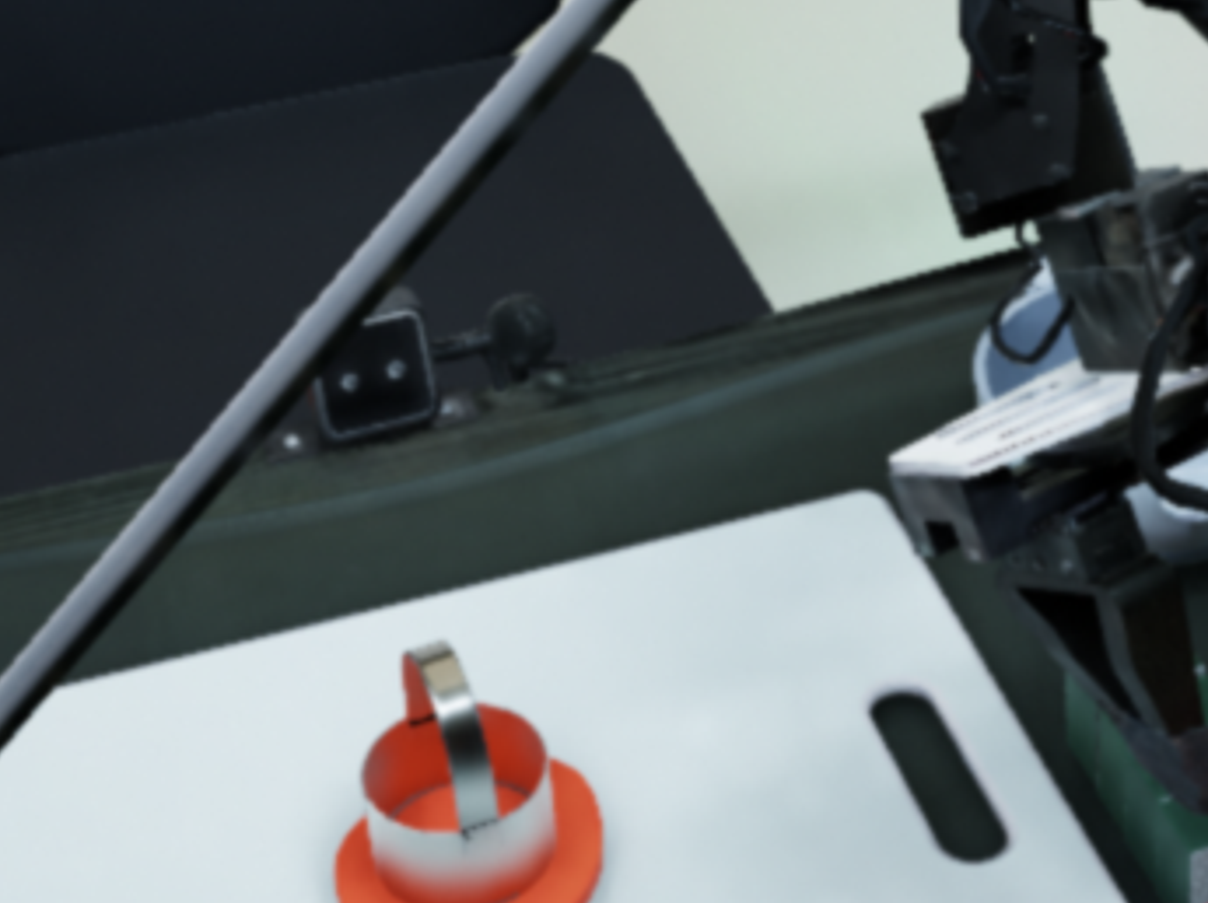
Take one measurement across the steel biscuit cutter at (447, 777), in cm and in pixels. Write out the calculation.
Real size ≈ 5.7 cm
Opposite edges: (361, 787), (549, 767)
Size in pixels = √((549 - 361)² + (787 - 767)²) = 189 px
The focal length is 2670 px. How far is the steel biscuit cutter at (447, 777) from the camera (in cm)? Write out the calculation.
Distance from the camera = focal length · real size / size in pixels = 2670 · 5.7 / 189 = 80.5 cm
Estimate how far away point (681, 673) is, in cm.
88.2
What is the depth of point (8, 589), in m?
0.955
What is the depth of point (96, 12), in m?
1.496
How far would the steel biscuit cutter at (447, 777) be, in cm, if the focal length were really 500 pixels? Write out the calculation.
Distance from the camera = focal length · real size / size in pixels = 500 · 5.7 / 189 = 15.1 cm
